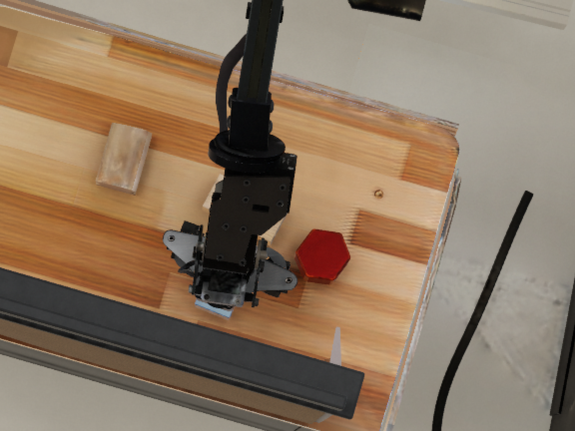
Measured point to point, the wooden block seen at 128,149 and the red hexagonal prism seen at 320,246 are 0.17 meters apart.
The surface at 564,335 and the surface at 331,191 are 0.60 meters apart.
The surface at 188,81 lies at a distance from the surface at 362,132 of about 0.14 meters.
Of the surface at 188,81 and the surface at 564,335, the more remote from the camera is the surface at 564,335.
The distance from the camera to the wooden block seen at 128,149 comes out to 1.88 meters.
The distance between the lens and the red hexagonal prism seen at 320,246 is 1.86 meters.
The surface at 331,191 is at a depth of 1.91 meters.
